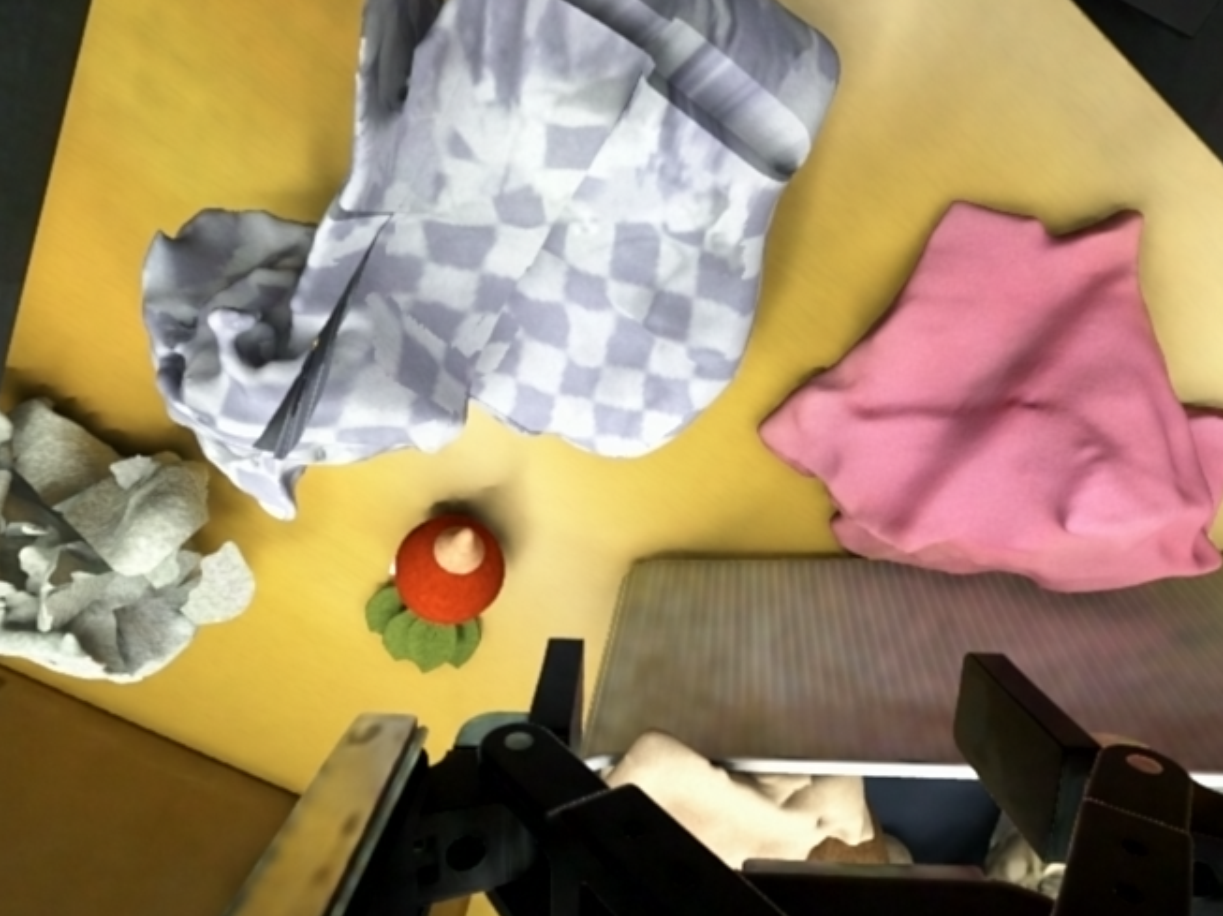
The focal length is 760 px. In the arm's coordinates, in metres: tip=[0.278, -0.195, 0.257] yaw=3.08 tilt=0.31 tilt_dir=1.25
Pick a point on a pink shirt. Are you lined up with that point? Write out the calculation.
Pink shirt: at (1034, 411)
Spot straight below the gripper: (747, 337)
Error right in the picture ≈ 0.129 m
Error up in the picture ≈ -0.026 m
Picture right, in the arm's axes = (cos(yaw), sin(yaw)) = (cos(3.08), sin(3.08)) = (-0.998, 0.062)
Picture up, in the arm's axes = (-sin(yaw), cos(yaw)) = (-0.062, -0.998)
Move = error right × picture right + error up × picture up = 0.129 × (-0.998, 0.062) + (-0.026) × (-0.062, -0.998) = (-0.127, 0.034) m
Goal = tip + move = (0.278, -0.195) + (-0.127, 0.034) = (0.151, -0.161) m
Distance to move = √((-0.127)² + 0.034²) = 0.131 m
Lined up (within 0.02 m)? 0.131 ≥ 0.02, so no
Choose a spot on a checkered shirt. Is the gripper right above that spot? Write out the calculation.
Checkered shirt: at (570, 171)
Spot straight below the gripper: (747, 337)
Error right in the picture ≈ -0.071 m
Error up in the picture ≈ 0.069 m
Picture right, in the arm's axes = (cos(yaw), sin(yaw)) = (cos(3.08), sin(3.08)) = (-0.998, 0.062)
Picture up, in the arm's axes = (-sin(yaw), cos(yaw)) = (-0.062, -0.998)
Move = error right × picture right + error up × picture up = -0.071 × (-0.998, 0.062) + 0.069 × (-0.062, -0.998) = (0.067, -0.073) m
Goal = tip + move = (0.278, -0.195) + (0.067, -0.073) = (0.345, -0.268) m
Distance to move = √(0.067² + (-0.073)²) = 0.099 m
Lined up (within 0.02 m)? 0.099 ≥ 0.02, so no
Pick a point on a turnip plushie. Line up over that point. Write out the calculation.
Turnip plushie: at (450, 557)
Spot straight below the gripper: (747, 337)
Error right in the picture ≈ -0.146 m
Error up in the picture ≈ -0.134 m
Picture right, in the arm's axes = (cos(yaw), sin(yaw)) = (cos(3.08), sin(3.08)) = (-0.998, 0.062)
Picture up, in the arm's axes = (-sin(yaw), cos(yaw)) = (-0.062, -0.998)
Move = error right × picture right + error up × picture up = -0.146 × (-0.998, 0.062) + (-0.134) × (-0.062, -0.998) = (0.154, 0.125) m
Goal = tip + move = (0.278, -0.195) + (0.154, 0.125) = (0.432, -0.070) m
Distance to move = √(0.154² + 0.125²) = 0.198 m
Lined up to begin with (within 0.02 m)? 0.198 ≥ 0.02, so no
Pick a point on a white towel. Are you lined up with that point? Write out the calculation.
White towel: at (19, 527)
Spot straight below the gripper: (747, 337)
Error right in the picture ≈ -0.373 m
Error up in the picture ≈ -0.119 m
Picture right, in the arm's axes = (cos(yaw), sin(yaw)) = (cos(3.08), sin(3.08)) = (-0.998, 0.062)
Picture up, in the arm's axes = (-sin(yaw), cos(yaw)) = (-0.062, -0.998)
Move = error right × picture right + error up × picture up = -0.373 × (-0.998, 0.062) + (-0.119) × (-0.062, -0.998) = (0.380, 0.096) m
Goal = tip + move = (0.278, -0.195) + (0.380, 0.096) = (0.658, -0.099) m
Distance to move = √(0.380² + 0.096²) = 0.392 m
Lined up (within 0.02 m)? 0.392 ≥ 0.02, so no
